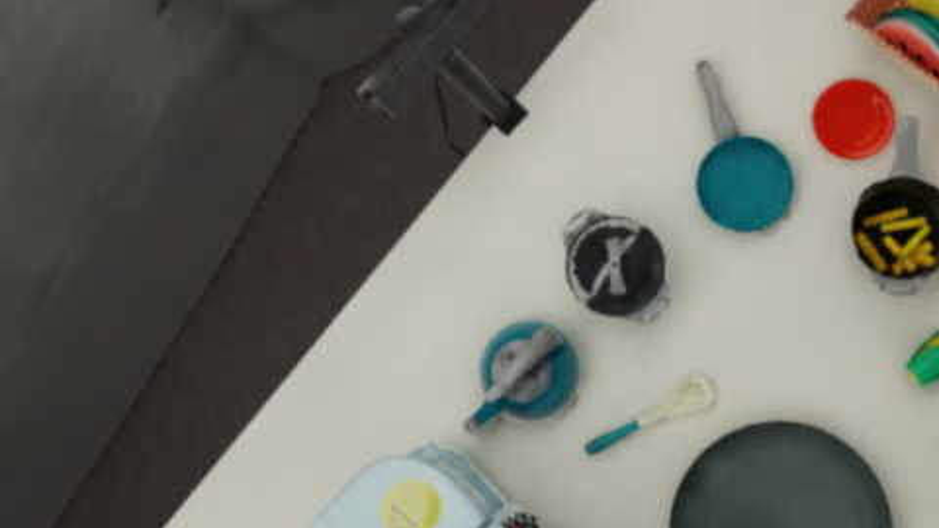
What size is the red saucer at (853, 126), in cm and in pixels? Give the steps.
True size ≈ 9.7 cm
Edges: (823, 90), (881, 148)
Apparent size = sqrt((881 - 823)^2 + (148 - 90)^2) = 82 px
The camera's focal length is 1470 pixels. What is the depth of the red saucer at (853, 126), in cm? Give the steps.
Depth = focal length * true size / apparent size = 1470 * 9.7 / 82 = 173.9 cm
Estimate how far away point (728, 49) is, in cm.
176.1
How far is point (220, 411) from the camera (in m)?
2.56
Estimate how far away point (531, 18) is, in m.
2.59
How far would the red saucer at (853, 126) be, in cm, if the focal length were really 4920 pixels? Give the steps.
Depth = focal length * true size / apparent size = 4920 * 9.7 / 82 = 582.0 cm
